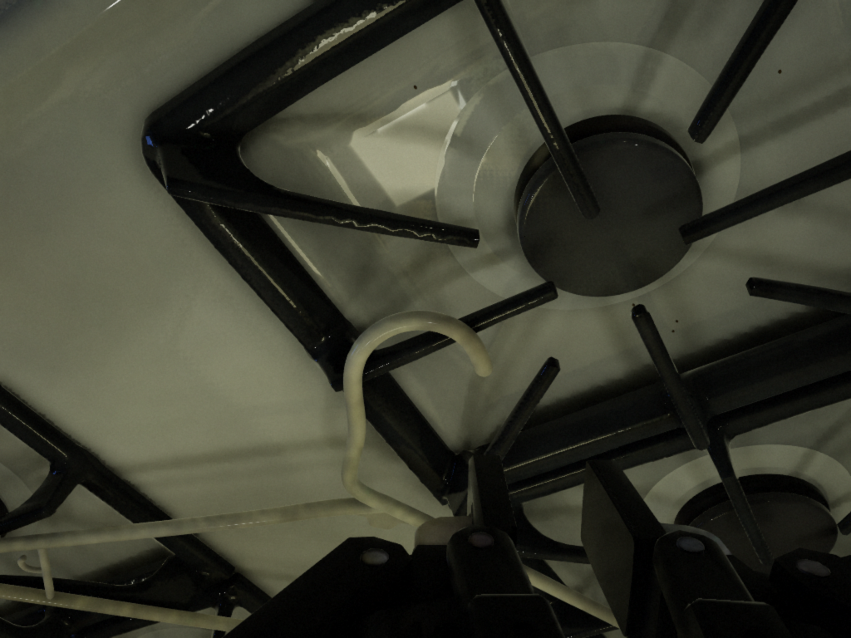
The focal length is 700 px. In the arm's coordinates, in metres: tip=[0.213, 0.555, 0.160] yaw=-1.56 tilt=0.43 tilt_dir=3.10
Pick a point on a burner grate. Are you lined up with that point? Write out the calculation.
Burner grate: at (248, 83)
Going straight down, the gripper lands at: (508, 217)
Error right in the picture ≈ -0.090 m
Error up in the picture ≈ 0.057 m
Picture right, in the arm's axes = (cos(yaw), sin(yaw)) = (cos(-1.56), sin(-1.56)) = (0.011, -1.000)
Picture up, in the arm's axes = (-sin(yaw), cos(yaw)) = (1.000, 0.011)
Move = error right × picture right + error up × picture up = -0.090 × (0.011, -1.000) + 0.057 × (1.000, 0.011) = (0.056, 0.091) m
Goal = tip + move = (0.213, 0.555) + (0.056, 0.091) = (0.269, 0.646) m
Length of the move = √(0.056² + 0.091²) = 0.107 m
Lined up (within 0.02 m)? 0.107 ≥ 0.02, so no
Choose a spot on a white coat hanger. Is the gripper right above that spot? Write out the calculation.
White coat hanger: at (386, 507)
Going straight down, the gripper lands at: (508, 217)
Error right in the picture ≈ -0.045 m
Error up in the picture ≈ -0.121 m
Picture right, in the arm's axes = (cos(yaw), sin(yaw)) = (cos(-1.56), sin(-1.56)) = (0.011, -1.000)
Picture up, in the arm's axes = (-sin(yaw), cos(yaw)) = (1.000, 0.011)
Move = error right × picture right + error up × picture up = -0.045 × (0.011, -1.000) + (-0.121) × (1.000, 0.011) = (-0.121, 0.044) m
Goal = tip + move = (0.213, 0.555) + (-0.121, 0.044) = (0.092, 0.599) m
Length of the move = √((-0.121)² + 0.044²) = 0.129 m
Lined up (within 0.02 m)? 0.129 ≥ 0.02, so no
